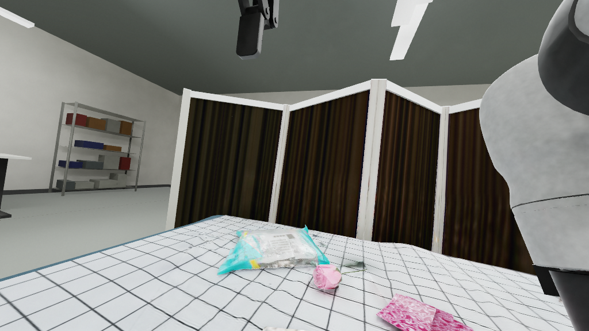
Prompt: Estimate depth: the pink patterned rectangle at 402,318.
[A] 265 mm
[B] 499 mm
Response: [A]

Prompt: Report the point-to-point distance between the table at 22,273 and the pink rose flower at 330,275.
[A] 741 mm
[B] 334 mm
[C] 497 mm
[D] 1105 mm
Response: [C]

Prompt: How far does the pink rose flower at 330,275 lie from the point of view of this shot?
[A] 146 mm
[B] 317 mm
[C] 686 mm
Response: [B]

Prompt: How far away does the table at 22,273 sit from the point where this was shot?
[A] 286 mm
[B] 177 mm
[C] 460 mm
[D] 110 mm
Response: [A]

